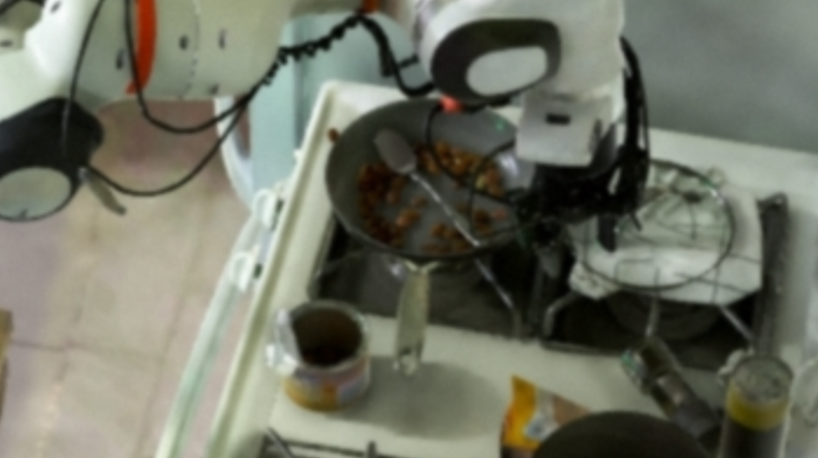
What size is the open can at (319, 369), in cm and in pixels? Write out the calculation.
Actual size ≈ 10.5 cm
Endpoints: (319, 299), (319, 413)
Size in pixels = 413 - 299 = 114 px
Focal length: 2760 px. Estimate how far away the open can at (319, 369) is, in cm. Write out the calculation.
Depth = focal length * actual size / size in pixels = 2760 * 10.5 / 114 = 254.2 cm
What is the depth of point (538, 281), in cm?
264.6
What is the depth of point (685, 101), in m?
2.79
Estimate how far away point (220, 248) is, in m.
3.90
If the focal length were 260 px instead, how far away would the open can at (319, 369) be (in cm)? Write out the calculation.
Depth = focal length * actual size / size in pixels = 260 * 10.5 / 114 = 23.9 cm
